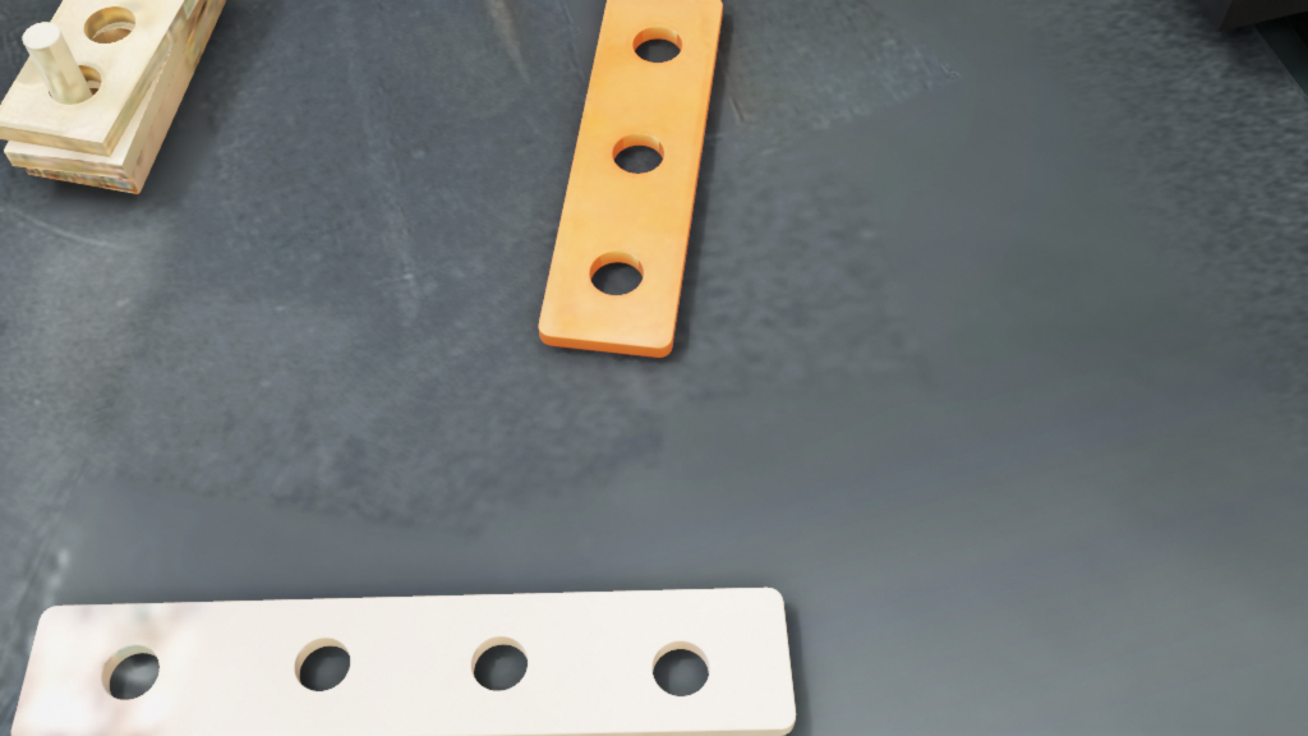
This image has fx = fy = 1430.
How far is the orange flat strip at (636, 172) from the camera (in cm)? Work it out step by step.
Physical size ≈ 3.1 cm
Endpoints: (572, 163), (697, 182)
Size in pixels = sqrt((697 - 572)^2 + (182 - 163)^2) = 126 px
Distance from the camera = focal length * physical size / size in pixels = 1430 * 3.1 / 126 = 35.2 cm
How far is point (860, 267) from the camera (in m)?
0.334
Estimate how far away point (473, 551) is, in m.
0.297
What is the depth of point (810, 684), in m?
0.282
